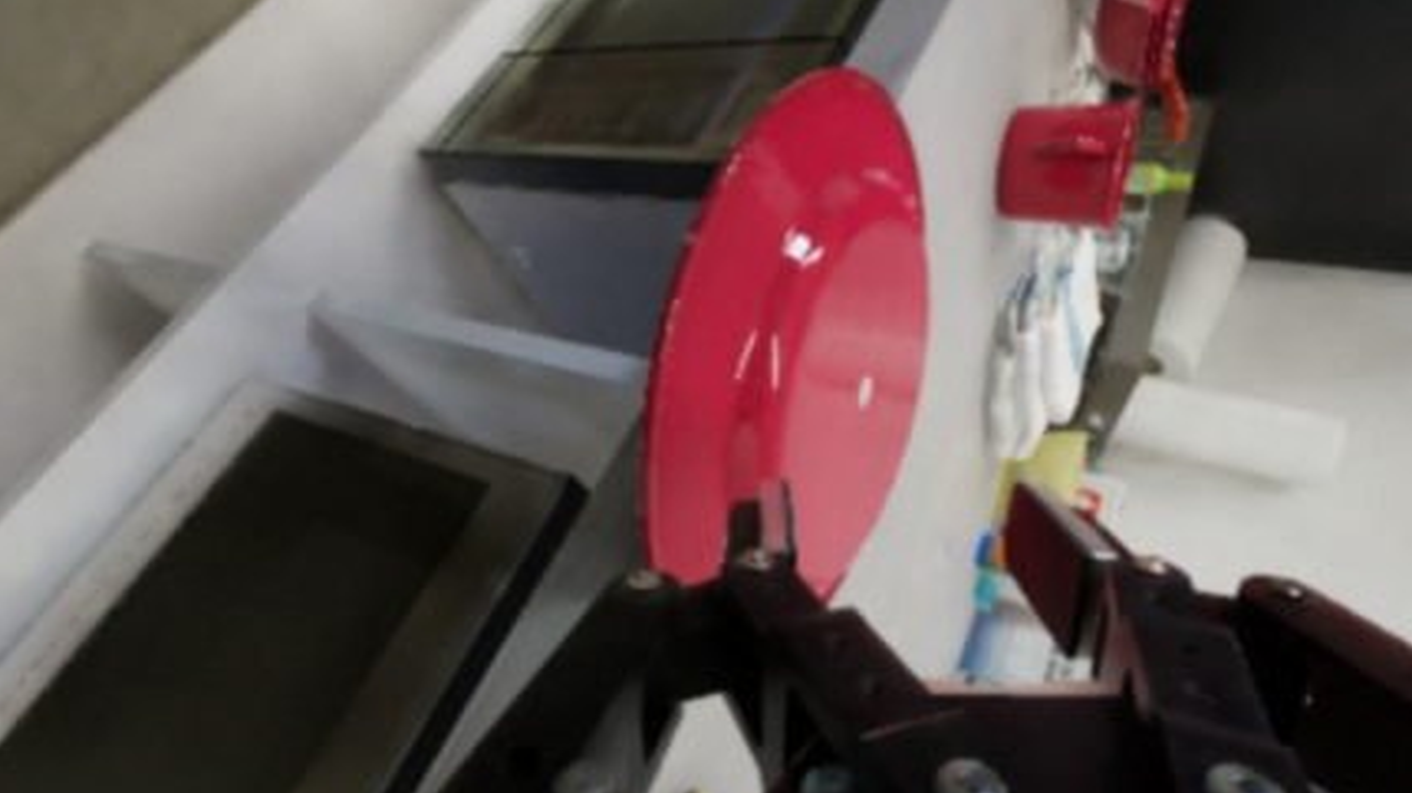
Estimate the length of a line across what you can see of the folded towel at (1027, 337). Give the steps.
Physical span: about 19.0 cm
Opposite edges: (1021, 460), (1032, 259)
Span in pixels = sqrt((1032 - 1021)^2 + (460 - 259)^2) = 201 px
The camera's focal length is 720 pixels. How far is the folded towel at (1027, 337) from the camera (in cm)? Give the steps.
Depth = focal length * physical span / span in pixels = 720 * 19.0 / 201 = 68.1 cm
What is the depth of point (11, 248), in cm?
65.6
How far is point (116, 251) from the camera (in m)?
0.68
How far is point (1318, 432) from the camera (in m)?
0.89
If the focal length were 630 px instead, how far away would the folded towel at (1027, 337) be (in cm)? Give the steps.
Depth = focal length * physical span / span in pixels = 630 * 19.0 / 201 = 59.6 cm
